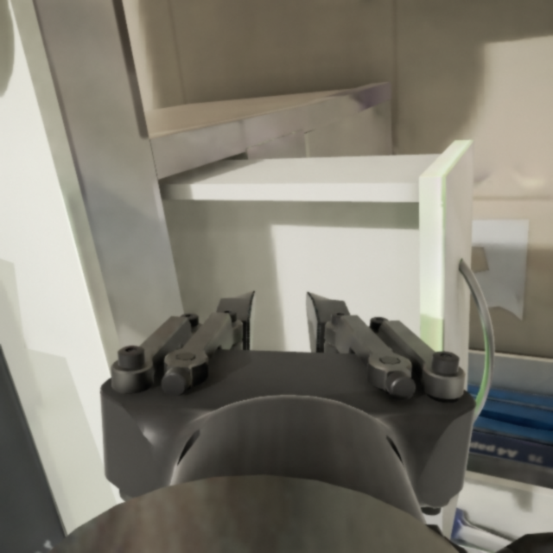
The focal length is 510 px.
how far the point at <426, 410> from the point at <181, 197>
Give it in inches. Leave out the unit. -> 12.2
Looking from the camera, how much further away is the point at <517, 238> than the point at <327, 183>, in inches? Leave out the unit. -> 23.4
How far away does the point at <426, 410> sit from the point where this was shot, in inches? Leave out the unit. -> 4.7
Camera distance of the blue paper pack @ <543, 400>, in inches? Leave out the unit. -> 38.1
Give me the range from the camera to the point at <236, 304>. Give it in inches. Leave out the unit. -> 7.8
